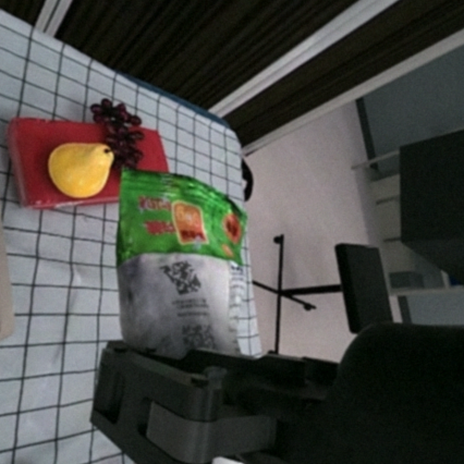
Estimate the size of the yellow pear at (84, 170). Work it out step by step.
Real size ~ 7.6 cm
Edge pixels: (49, 170), (108, 170)
Apparent size = 108 - 49 = 59 px
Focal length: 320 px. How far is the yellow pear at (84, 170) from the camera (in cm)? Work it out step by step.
Depth = focal length * real size / apparent size = 320 * 7.6 / 59 = 41.2 cm
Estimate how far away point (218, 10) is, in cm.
73.4
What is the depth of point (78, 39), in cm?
85.2
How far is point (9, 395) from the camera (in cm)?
39.1
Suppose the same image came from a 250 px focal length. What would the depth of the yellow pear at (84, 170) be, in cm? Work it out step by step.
Depth = focal length * real size / apparent size = 250 * 7.6 / 59 = 32.2 cm
